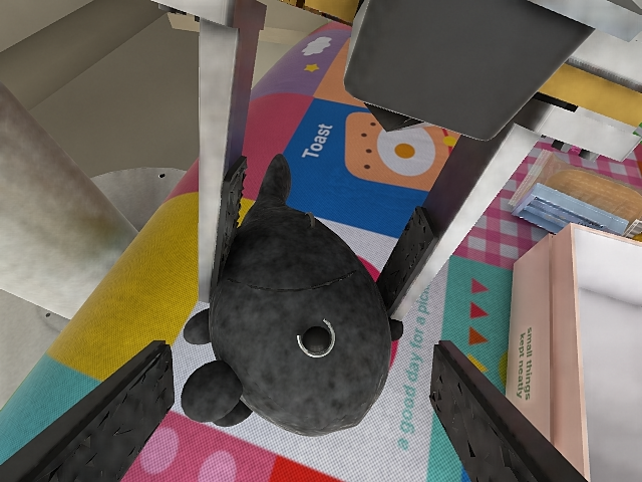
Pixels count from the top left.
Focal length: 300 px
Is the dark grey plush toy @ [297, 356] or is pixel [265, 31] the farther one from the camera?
Pixel [265, 31]
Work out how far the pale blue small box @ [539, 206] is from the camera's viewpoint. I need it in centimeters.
28.1 cm
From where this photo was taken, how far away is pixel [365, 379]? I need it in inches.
3.6 in
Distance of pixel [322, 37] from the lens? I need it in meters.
0.515 m
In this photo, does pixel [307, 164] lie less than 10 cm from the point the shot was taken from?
No
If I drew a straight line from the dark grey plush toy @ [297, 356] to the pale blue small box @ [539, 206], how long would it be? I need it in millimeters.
294 mm
